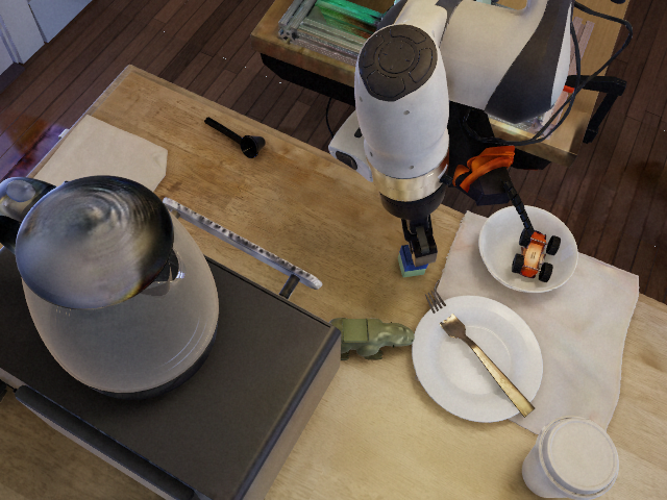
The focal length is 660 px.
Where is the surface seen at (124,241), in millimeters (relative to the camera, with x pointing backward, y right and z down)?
(-482, -152, -6)

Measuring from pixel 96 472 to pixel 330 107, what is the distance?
5.486 feet

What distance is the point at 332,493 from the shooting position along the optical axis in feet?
2.623

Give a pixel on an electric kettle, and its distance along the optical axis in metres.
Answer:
[95, 241], 0.478 metres

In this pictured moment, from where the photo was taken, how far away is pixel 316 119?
2234mm

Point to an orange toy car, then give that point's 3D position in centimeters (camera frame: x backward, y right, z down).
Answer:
(524,263), at (-94.5, 27.2, 1.9)

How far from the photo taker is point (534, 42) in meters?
0.588

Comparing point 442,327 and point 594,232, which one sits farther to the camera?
point 594,232

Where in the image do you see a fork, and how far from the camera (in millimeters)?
(455, 332), 888 millimeters

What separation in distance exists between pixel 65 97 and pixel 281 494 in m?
1.827

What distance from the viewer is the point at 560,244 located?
92.0 centimetres

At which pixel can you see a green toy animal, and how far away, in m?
(370, 338), 0.839 m

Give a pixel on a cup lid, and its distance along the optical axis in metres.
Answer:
[577, 457], 0.718 metres

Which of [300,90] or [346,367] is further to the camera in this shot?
[300,90]

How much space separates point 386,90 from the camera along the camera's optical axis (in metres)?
0.568

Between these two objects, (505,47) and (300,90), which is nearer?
(505,47)

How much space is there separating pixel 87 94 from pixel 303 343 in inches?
72.79

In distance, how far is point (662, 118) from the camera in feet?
7.664

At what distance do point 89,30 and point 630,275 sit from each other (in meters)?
2.072

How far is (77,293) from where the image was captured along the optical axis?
470 mm

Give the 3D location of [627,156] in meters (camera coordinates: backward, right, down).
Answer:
(-2.243, 0.994, -0.315)

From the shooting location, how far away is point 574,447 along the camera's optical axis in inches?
28.49
